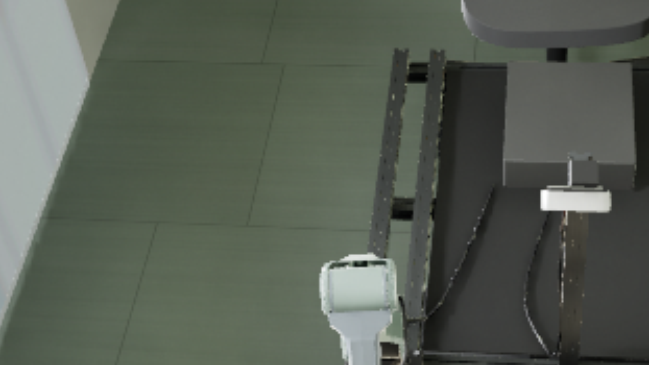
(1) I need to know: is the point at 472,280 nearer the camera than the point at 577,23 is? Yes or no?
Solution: Yes.
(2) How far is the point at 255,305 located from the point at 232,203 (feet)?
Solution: 1.1 feet.
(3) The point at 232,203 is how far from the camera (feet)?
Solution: 11.3 feet.
